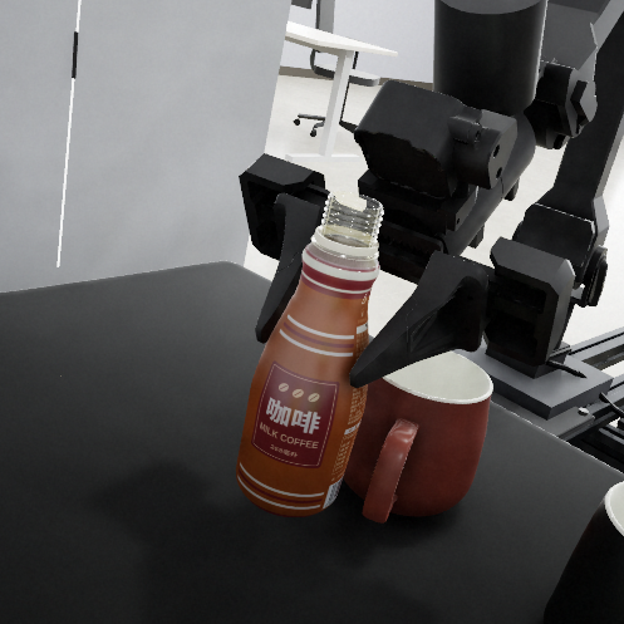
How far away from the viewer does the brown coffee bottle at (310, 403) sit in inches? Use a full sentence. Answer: The z-distance from the camera to the brown coffee bottle at (310, 403) is 15.0 in.
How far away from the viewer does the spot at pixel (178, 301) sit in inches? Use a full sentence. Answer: The z-distance from the camera to the spot at pixel (178, 301) is 29.2 in.
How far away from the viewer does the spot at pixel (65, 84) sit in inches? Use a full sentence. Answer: The z-distance from the camera to the spot at pixel (65, 84) is 27.3 in.
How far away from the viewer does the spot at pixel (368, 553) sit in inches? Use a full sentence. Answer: The z-distance from the camera to the spot at pixel (368, 553) is 18.1 in.
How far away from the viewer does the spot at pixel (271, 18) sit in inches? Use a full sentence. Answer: The z-distance from the camera to the spot at pixel (271, 18) is 33.0 in.
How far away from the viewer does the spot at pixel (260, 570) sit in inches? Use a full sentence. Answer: The z-distance from the camera to the spot at pixel (260, 570) is 16.9 in.
